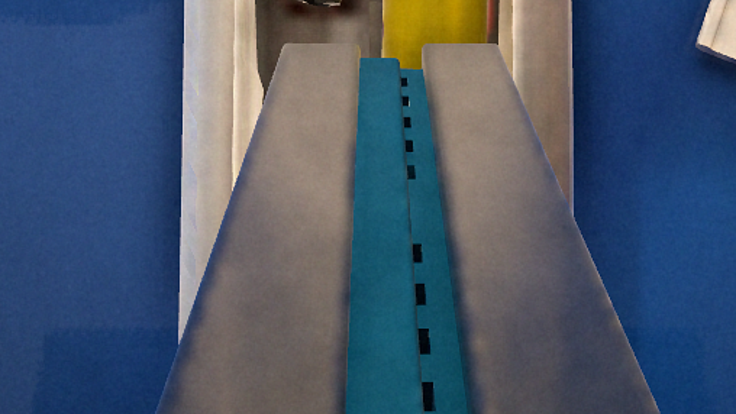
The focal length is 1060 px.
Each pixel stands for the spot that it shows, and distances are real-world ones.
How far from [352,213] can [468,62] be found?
2.5 centimetres

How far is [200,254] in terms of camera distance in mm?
98

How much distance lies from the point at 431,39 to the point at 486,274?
53 mm

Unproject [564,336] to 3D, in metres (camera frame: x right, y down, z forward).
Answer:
(0.008, 0.005, 0.044)

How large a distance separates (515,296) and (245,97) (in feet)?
0.194

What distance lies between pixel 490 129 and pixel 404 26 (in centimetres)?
3.7

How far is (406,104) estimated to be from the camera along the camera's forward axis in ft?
0.244

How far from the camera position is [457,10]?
0.324ft

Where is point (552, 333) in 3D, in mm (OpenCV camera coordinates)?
(8, 5, 44)

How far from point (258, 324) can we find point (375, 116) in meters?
0.027

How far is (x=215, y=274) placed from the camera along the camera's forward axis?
4.9cm

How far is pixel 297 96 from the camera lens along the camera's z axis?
70 millimetres

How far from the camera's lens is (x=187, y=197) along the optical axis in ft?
0.324

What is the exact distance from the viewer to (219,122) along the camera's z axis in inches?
3.84

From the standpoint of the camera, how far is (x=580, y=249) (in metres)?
0.051

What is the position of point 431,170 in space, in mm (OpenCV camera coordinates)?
(4, -2, 63)

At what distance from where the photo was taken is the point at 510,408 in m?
0.039
